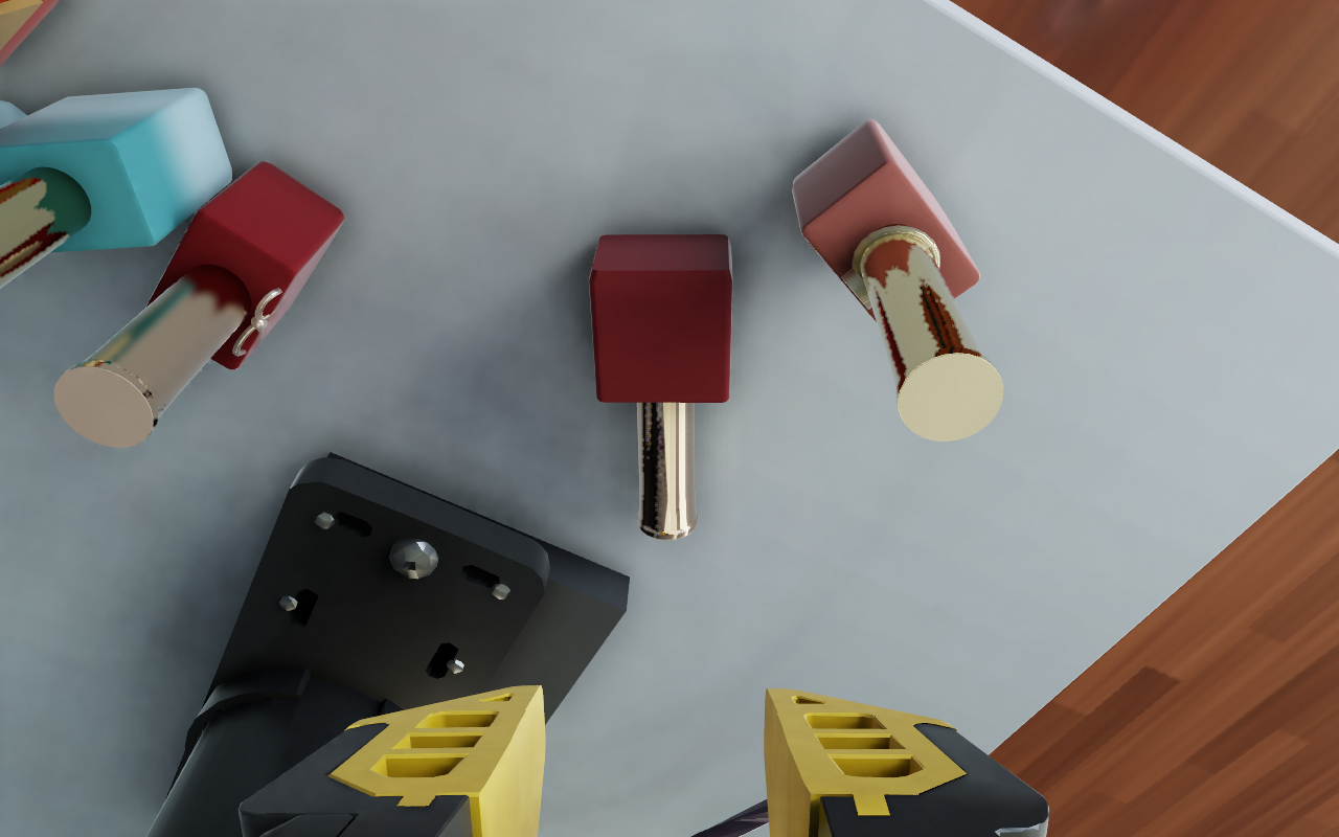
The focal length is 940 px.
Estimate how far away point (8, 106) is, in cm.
20.2
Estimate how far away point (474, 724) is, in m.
0.148
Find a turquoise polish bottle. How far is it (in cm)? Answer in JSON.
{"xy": [145, 139], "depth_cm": 17.7}
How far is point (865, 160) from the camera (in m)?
0.174
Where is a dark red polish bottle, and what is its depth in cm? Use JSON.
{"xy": [680, 327], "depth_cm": 20.5}
